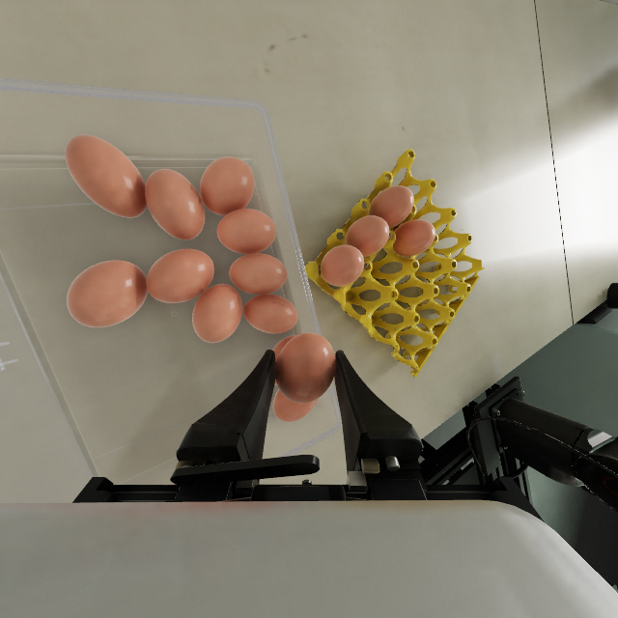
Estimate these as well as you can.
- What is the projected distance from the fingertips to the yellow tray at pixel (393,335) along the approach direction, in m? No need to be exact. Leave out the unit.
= 0.09
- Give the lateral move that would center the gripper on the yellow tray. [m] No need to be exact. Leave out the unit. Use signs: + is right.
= 0.11
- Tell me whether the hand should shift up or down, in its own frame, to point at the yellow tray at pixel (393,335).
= down
